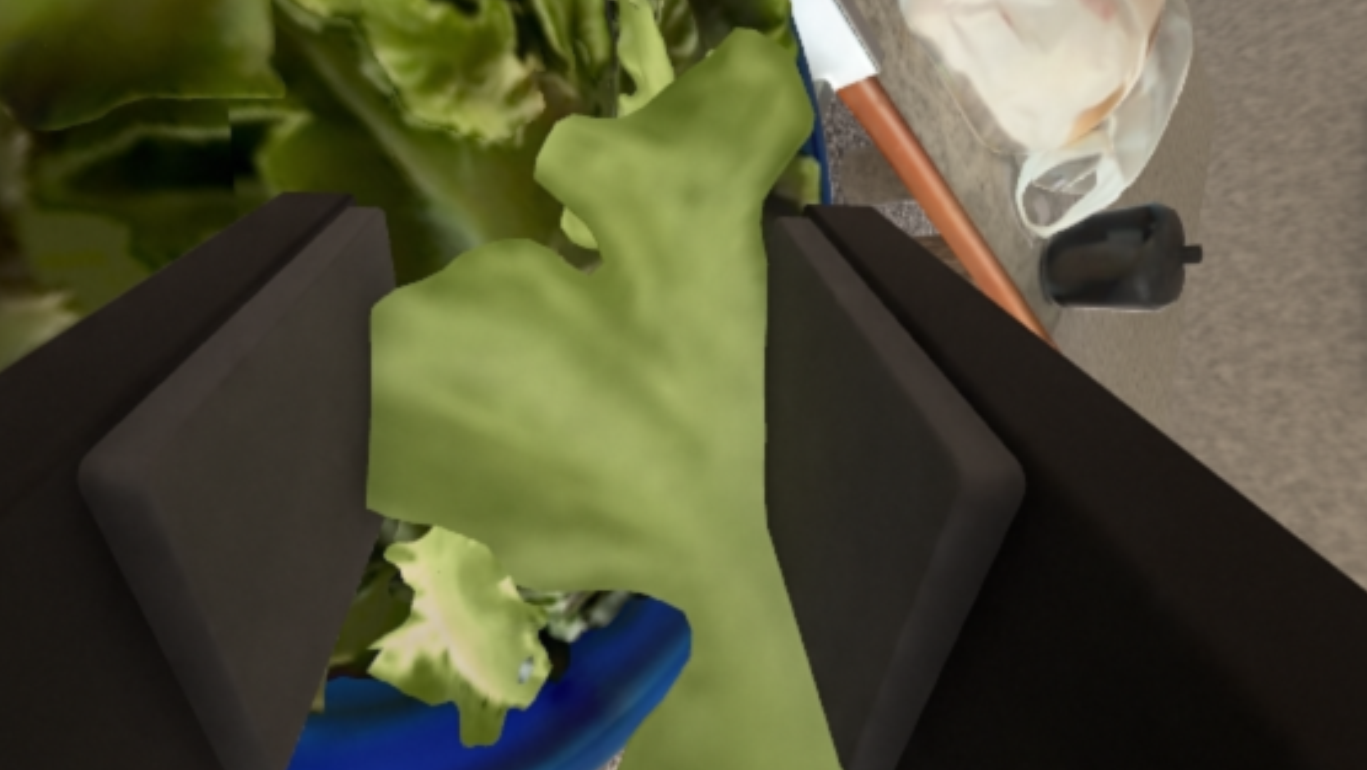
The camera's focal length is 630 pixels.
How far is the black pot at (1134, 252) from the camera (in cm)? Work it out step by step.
Physical span ≈ 12.9 cm
Opposite edges: (1124, 206), (1124, 309)
Span in pixels = 309 − 206 = 103 px
Distance from the camera = focal length × physical span ÷ span in pixels = 630 × 12.9 ÷ 103 = 78.9 cm
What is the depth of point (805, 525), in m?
0.050
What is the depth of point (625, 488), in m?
0.060
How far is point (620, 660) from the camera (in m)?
0.201
